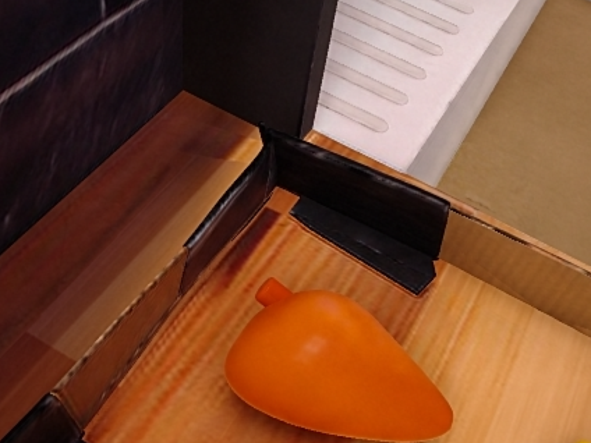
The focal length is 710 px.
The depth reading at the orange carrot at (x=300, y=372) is 0.155 m.
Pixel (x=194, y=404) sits 0.179 m from the camera.
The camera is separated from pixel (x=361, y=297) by 0.205 m.
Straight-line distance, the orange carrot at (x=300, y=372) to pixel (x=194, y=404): 0.038 m.
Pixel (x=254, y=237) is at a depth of 0.214 m.
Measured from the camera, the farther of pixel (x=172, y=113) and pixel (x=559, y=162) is pixel (x=559, y=162).
